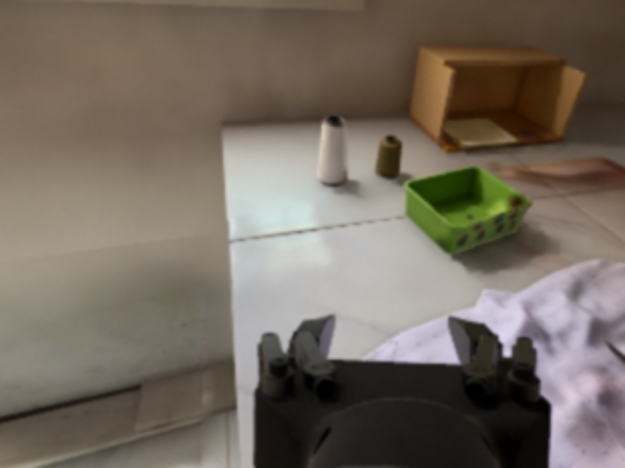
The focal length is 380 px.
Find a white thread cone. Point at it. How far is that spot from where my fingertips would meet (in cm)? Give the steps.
Where the fingertips would meet: at (392, 321), depth: about 23.4 cm
White thread cone: at (330, 149), depth: about 59.2 cm
Ahead = object depth - fingertip depth = 59.2 - 23.4 = 35.8 cm
Right of the fingertips: about -7.3 cm
Down from the fingertips: about -17.4 cm
Straight-line distance = sqrt(ahead^2 + right^2 + down^2) = sqrt(35.8^2 + (-7.3)^2 + (-17.4)^2) = 40.5 cm
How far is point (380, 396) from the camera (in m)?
0.117
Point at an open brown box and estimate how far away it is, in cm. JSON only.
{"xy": [495, 75], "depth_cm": 90.4}
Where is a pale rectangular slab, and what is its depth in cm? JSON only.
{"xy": [491, 133], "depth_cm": 82.9}
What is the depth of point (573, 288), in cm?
45.5
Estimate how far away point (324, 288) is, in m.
0.445
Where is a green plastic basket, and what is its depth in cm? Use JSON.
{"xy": [497, 217], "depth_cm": 50.5}
